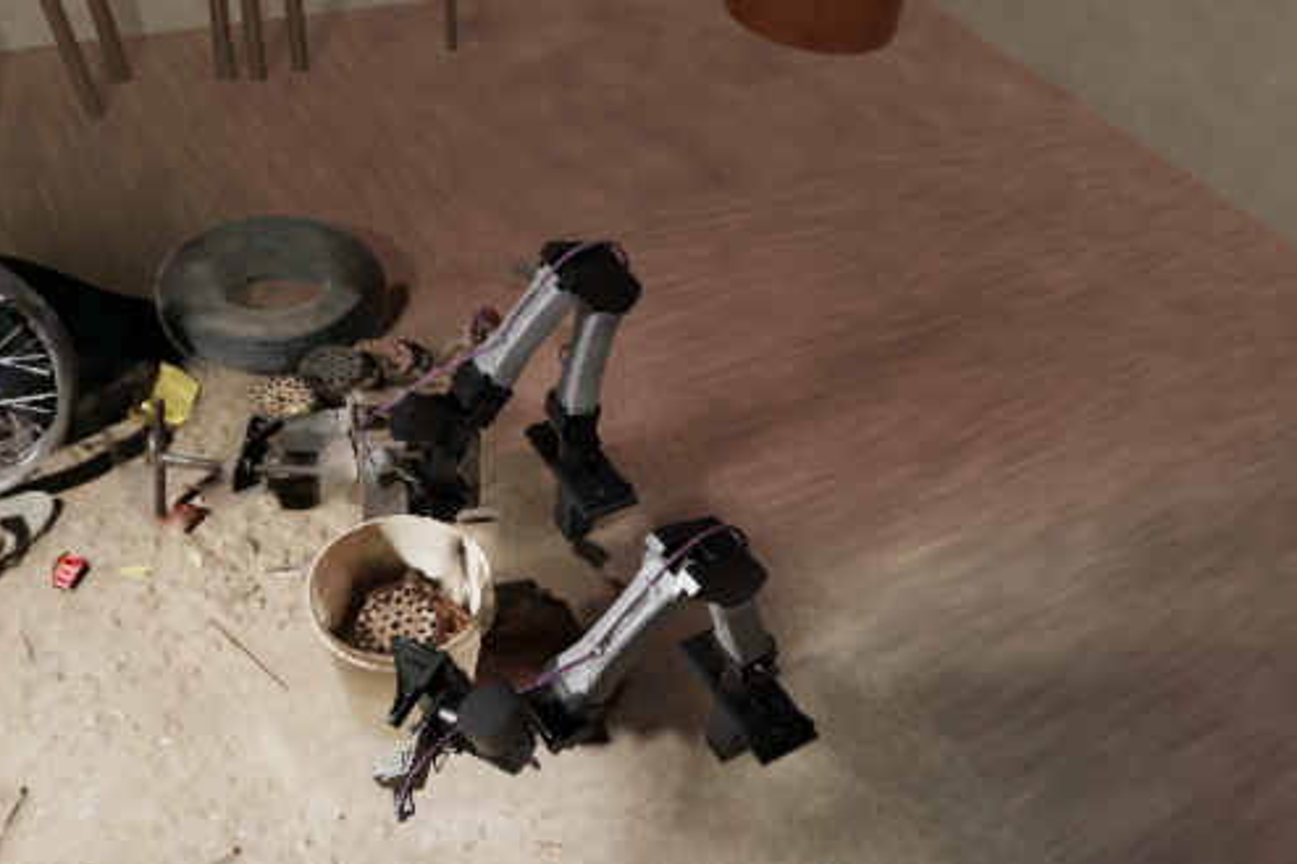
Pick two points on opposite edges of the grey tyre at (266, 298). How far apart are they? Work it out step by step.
True span ≈ 43.4 cm
Edge pixels: (155, 298), (387, 298)
Span in the image = 387 - 155 = 232 px
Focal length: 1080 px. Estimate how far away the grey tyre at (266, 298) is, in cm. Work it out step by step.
Distance from the camera = focal length · true span / span in the image = 1080 · 43.4 / 232 = 202.0 cm
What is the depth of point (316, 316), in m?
2.07
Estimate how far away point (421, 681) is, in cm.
123.3
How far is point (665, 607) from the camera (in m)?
1.19
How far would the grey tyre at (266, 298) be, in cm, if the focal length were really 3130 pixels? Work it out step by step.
Distance from the camera = focal length · true span / span in the image = 3130 · 43.4 / 232 = 585.5 cm
